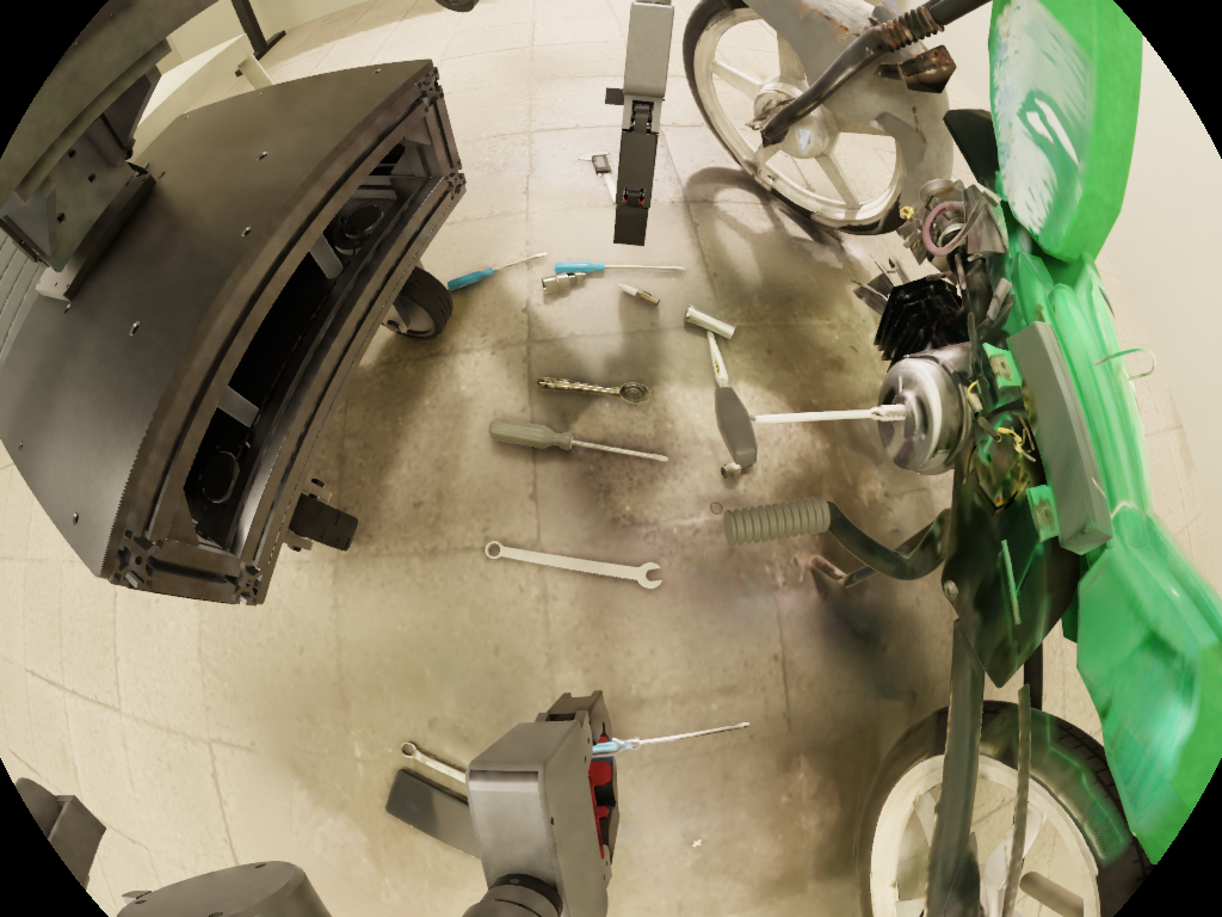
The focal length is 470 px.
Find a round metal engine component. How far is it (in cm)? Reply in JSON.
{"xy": [918, 377], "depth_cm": 33.7}
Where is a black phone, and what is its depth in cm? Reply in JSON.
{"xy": [454, 818], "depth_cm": 44.8}
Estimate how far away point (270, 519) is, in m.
0.33
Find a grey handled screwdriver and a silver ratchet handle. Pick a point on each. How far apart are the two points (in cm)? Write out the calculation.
Grey handled screwdriver: at (536, 437), depth: about 59.7 cm
Silver ratchet handle: at (635, 395), depth: about 62.4 cm
Offset across the image: about 14.1 cm
Depth offset = 62.4 - 59.7 = 2.7 cm
Total distance = sqrt(offset across the image^2 + depth offset^2) = sqrt(14.1^2 + 2.7^2) = 14.4 cm
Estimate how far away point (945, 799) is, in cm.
25.4
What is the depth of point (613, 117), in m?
0.89
